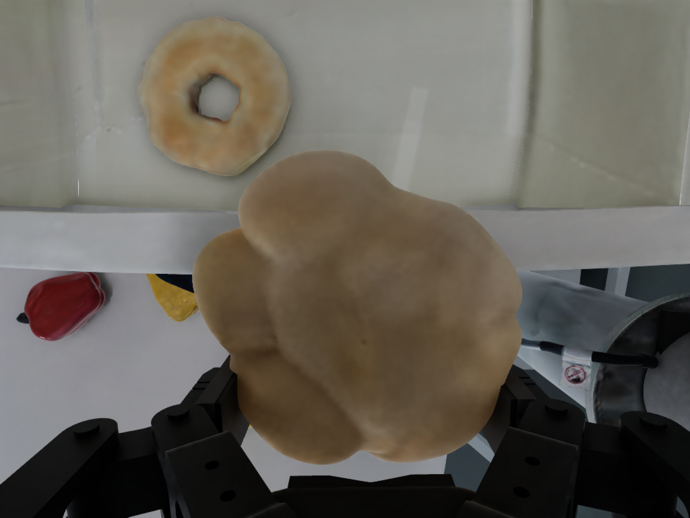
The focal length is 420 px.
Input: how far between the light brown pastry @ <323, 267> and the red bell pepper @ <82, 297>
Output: ~42.8 cm
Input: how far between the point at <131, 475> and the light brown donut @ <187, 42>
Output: ~27.6 cm
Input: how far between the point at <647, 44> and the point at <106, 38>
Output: ~33.2 cm
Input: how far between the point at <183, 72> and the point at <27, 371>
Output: ~43.0 cm
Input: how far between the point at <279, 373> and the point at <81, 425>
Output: ~4.8 cm
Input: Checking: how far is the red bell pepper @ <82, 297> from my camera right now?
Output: ~44.0 cm
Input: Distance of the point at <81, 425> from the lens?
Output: ~9.5 cm
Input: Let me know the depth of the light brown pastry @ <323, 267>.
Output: ~10.7 cm
